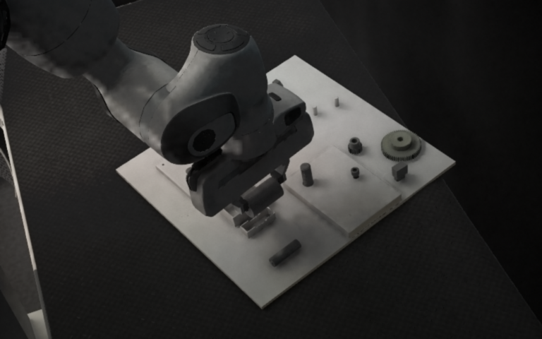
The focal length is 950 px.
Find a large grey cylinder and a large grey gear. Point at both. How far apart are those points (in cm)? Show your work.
Large grey cylinder: pixel (262, 194), depth ≈ 135.6 cm
Large grey gear: pixel (411, 147), depth ≈ 146.8 cm
Offset across the image ≈ 23.9 cm
Depth offset = 146.8 − 135.6 = 11.2 cm
Straight-line distance = √(offset across the image² + depth offset²) = √(23.9² + 11.2²) = 26.4 cm
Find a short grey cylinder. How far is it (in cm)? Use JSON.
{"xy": [308, 170], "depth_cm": 141.2}
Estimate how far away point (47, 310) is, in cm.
136.6
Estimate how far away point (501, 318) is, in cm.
124.7
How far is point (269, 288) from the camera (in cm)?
132.9
